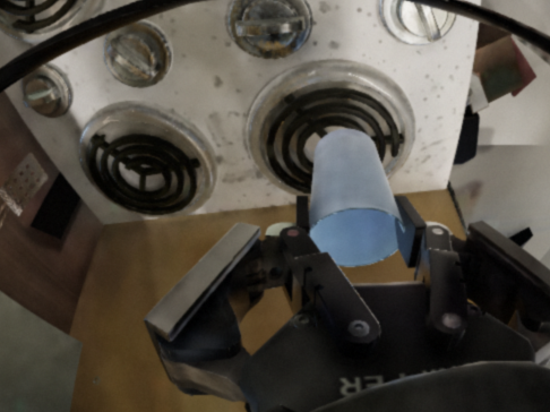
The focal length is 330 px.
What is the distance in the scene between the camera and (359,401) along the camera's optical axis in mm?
42

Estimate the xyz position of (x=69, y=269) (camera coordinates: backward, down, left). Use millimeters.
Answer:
(-288, 65, 214)

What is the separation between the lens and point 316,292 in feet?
0.29

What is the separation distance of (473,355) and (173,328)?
78 millimetres

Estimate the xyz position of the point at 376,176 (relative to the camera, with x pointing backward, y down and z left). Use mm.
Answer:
(-154, -15, -49)

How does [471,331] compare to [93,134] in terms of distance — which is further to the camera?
[93,134]

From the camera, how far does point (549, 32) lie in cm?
57.5

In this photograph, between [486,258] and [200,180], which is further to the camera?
[200,180]

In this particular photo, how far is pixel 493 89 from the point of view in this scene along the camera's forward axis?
616 millimetres

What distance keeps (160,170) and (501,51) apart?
727 millimetres

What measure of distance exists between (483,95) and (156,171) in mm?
731

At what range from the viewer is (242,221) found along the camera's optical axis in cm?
31.5

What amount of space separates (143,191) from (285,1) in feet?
0.68

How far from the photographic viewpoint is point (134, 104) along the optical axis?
22.6cm

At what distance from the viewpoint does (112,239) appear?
1.101 feet

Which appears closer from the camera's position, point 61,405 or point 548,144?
point 61,405

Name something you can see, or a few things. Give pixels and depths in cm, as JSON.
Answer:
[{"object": "blue cup", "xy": [353, 214], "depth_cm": 18.9}, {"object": "hanging spatula", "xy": [5, 192], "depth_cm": 16.8}, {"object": "hob knob", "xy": [137, 52], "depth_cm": 18.7}]

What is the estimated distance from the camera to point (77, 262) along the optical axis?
302 millimetres
